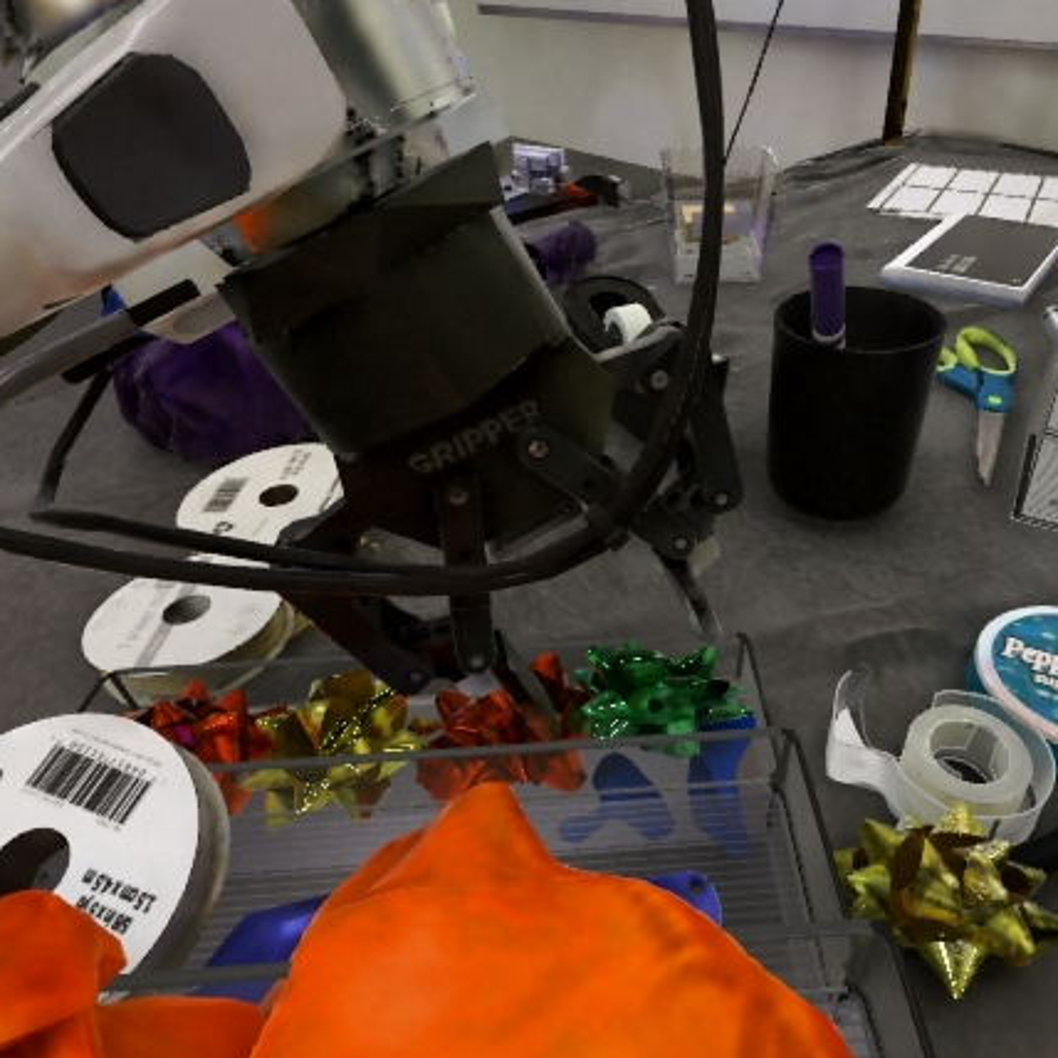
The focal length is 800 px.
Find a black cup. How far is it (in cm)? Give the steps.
Location: (898, 339)
Edge pixels: (846, 523), (862, 287)
Size in the image = √((862 - 846)² + (523 - 287)²) = 237 px
True size ≈ 12.7 cm
Distance = focal length · true size / size in the image = 800 · 12.7 / 237 = 42.9 cm
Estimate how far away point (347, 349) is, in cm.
18.4
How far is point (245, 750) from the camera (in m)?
0.309
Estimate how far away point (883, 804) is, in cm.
29.6
